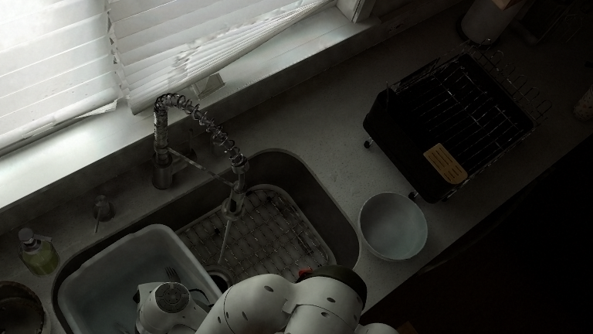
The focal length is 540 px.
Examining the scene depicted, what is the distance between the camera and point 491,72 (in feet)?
5.812

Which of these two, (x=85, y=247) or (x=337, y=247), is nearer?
(x=85, y=247)

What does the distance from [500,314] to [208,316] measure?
177.6 centimetres

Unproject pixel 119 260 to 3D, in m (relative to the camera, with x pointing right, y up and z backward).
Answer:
(-0.445, -0.235, -1.363)

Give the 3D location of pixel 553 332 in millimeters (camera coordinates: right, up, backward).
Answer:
(1130, -725, -2391)

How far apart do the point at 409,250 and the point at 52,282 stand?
0.859 metres

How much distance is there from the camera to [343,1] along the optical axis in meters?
1.504

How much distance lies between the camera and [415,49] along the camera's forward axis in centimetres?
175.1

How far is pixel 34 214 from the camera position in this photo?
1.267 metres

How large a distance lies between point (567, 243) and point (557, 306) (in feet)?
1.476

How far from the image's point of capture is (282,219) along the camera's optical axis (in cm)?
165.2

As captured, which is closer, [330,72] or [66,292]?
[66,292]

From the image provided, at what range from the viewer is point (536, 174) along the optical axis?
1619mm

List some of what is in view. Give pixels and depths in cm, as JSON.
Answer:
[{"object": "white bowl", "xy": [381, 223], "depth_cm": 143.8}, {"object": "slotted wooden panel", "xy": [448, 164], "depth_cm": 134.1}, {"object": "soap dispenser bottle", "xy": [48, 258], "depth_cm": 114.5}, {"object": "tap spout", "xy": [235, 209], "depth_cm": 115.7}, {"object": "black dish drying rack", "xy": [469, 114], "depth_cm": 156.0}, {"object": "metal sink grid", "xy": [294, 209], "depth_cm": 164.9}]

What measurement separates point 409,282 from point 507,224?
1.640ft

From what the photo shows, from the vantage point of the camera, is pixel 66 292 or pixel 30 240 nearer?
pixel 30 240

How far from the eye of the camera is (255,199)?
5.456 ft

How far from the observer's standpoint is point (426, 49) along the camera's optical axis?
5.778 feet
